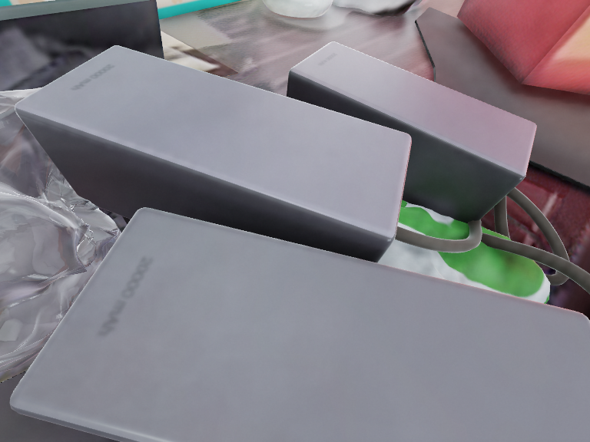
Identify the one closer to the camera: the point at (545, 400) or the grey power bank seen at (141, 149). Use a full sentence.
The point at (545, 400) and the grey power bank seen at (141, 149) differ in depth, and the closer of them is the point at (545, 400).

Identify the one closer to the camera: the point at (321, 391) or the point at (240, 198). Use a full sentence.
The point at (321, 391) and the point at (240, 198) differ in depth, and the closer of them is the point at (321, 391).

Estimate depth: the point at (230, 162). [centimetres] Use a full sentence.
The range from the camera to the point at (230, 162) is 9 cm.

